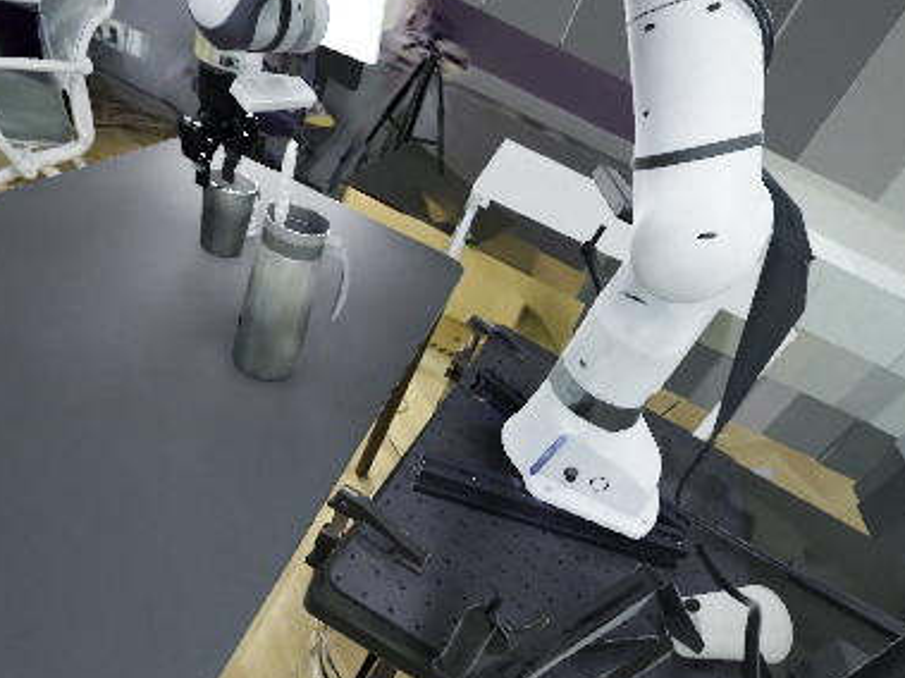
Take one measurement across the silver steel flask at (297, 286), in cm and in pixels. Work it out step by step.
True span: about 23.8 cm
Edges: (274, 381), (316, 210)
Span in pixels = sqrt((316 - 274)^2 + (381 - 210)^2) = 176 px
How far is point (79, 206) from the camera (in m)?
1.004
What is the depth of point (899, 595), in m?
0.956
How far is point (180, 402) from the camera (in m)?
0.768
